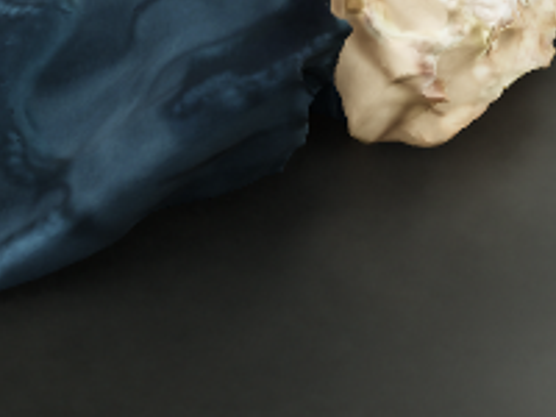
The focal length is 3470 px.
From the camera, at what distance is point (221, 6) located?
4.851 ft

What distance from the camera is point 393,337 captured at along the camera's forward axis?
4.788ft

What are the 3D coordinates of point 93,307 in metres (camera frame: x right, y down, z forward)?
(-0.078, 0.042, 1.476)

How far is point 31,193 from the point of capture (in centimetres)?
148.3

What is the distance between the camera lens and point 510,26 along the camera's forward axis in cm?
150.9

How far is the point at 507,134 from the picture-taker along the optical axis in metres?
1.54

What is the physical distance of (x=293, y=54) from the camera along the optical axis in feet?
4.79

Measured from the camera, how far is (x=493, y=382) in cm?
144.0

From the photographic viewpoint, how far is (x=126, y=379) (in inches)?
56.96

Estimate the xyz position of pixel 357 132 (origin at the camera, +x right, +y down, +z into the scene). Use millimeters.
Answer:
(35, -34, 1524)

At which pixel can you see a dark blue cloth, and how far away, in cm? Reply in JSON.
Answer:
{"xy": [43, 18], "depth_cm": 149.1}
